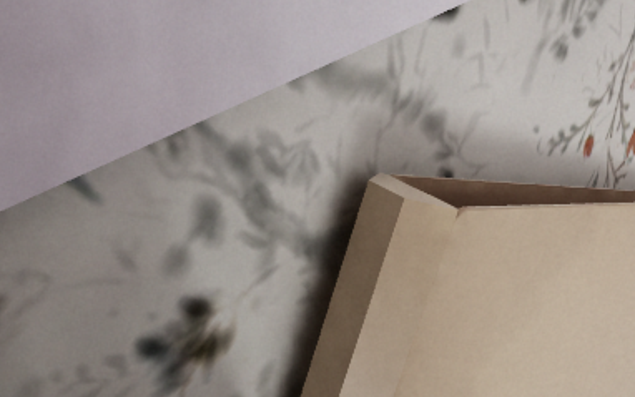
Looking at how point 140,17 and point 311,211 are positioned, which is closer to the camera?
point 140,17

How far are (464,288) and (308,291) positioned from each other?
2.5 cm

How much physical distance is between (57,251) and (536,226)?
81mm

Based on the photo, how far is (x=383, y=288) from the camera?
0.086 m

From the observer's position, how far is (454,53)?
0.097m

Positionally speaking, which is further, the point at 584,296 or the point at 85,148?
the point at 584,296

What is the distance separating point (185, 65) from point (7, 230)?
0.083 feet

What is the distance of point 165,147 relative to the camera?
6.7 cm

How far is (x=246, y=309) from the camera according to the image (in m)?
0.087

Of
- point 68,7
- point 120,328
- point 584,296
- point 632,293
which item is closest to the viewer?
point 68,7

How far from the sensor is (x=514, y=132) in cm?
12.0

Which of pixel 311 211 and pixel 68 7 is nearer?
pixel 68 7

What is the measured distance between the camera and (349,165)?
90mm

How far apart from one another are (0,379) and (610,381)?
19.6 centimetres

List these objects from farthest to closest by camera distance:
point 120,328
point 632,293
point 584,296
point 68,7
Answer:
point 632,293, point 584,296, point 120,328, point 68,7

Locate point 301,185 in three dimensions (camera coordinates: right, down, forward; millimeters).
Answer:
(-2, -2, 85)

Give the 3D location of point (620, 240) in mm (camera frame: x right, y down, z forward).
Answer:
(75, 10, 150)

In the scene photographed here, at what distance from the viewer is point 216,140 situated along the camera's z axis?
2.82 inches

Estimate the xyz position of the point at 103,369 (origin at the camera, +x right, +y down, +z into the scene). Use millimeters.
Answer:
(-27, 22, 74)

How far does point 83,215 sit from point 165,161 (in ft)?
0.036

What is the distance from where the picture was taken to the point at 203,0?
2.38 inches

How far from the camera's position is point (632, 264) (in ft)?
0.547

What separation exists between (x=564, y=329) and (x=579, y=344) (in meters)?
0.019
